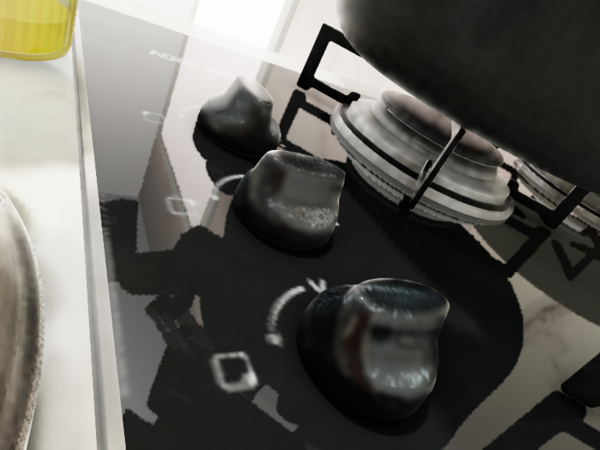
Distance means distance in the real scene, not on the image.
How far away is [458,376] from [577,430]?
42 mm

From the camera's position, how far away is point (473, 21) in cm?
15.7

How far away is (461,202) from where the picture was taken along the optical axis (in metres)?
0.25

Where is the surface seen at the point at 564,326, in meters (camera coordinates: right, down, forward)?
(0.115, 0.044, 0.189)

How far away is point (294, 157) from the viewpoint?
14.6 centimetres

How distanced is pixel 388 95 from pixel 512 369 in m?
0.20

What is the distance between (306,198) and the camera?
0.15 meters

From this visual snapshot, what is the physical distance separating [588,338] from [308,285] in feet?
0.45

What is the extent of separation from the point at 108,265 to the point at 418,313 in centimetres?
7.7

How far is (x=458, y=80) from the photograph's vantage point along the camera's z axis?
16.8cm

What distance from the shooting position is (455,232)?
22.2 centimetres

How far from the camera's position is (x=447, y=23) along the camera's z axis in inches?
6.40

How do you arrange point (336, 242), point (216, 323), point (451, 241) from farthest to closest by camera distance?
point (451, 241)
point (336, 242)
point (216, 323)

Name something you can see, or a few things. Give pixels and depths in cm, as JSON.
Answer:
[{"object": "hob grate", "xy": [314, 56], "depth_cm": 30.0}, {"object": "stove knob", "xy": [311, 192], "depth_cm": 14.6}]

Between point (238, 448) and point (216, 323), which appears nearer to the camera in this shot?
point (238, 448)

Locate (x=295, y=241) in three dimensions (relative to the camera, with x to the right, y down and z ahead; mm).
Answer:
(-1, 5, 144)

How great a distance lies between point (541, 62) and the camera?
0.495ft

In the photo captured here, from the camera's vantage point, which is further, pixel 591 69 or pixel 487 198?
pixel 487 198
